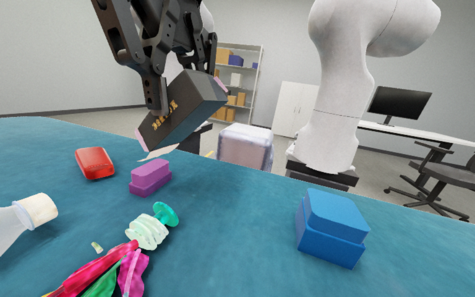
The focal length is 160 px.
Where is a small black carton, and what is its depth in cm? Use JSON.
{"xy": [198, 95], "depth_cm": 14.6}
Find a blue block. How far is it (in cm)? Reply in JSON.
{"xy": [328, 223], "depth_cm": 17.9}
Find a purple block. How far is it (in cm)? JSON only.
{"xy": [158, 172], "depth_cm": 26.5}
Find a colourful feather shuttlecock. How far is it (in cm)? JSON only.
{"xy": [148, 235], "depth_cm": 16.3}
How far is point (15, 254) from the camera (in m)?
0.15
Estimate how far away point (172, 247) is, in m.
0.18
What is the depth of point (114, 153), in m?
0.36
